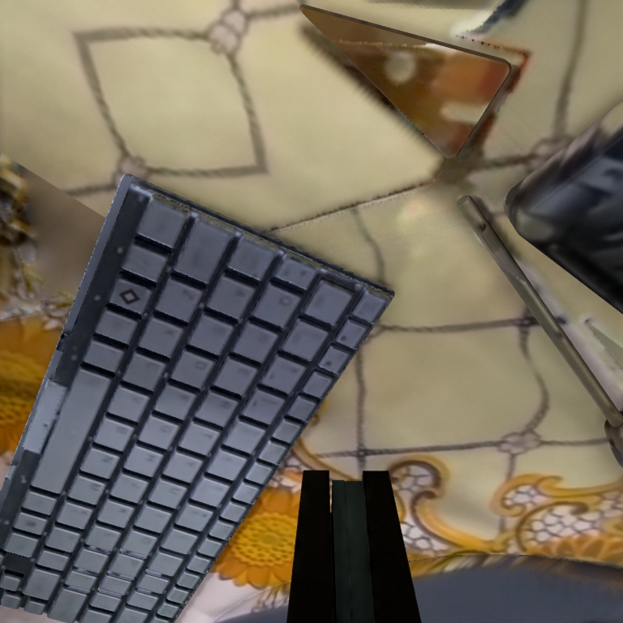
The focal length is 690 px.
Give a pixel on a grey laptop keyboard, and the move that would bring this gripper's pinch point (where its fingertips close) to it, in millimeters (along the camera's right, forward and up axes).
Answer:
[232,374], offset (-38, 164, 13)

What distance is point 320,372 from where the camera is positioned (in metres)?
0.285

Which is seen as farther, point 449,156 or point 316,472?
point 449,156

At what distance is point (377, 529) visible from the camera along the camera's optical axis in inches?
4.00

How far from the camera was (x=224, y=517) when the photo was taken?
330mm

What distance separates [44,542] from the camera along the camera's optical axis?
1.116 feet

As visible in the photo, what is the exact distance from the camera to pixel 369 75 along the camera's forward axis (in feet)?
0.721

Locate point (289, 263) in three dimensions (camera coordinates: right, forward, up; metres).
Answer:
(-0.008, 0.255, 0.018)

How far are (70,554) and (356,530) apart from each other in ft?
0.936

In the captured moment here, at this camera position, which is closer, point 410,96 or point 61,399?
point 410,96

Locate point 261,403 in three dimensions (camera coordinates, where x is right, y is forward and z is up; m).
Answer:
(-0.021, 0.292, -0.039)

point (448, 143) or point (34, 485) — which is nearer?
point (448, 143)

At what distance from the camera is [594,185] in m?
0.230

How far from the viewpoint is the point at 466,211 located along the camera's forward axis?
24.6 centimetres

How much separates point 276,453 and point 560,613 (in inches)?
6.87

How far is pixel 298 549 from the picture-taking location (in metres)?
0.099

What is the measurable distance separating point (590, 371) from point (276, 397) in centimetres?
12.9

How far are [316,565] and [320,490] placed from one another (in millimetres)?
13

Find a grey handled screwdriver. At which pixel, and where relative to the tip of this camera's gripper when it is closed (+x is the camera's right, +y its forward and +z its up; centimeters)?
(563,345), offset (9.4, 15.6, 2.5)
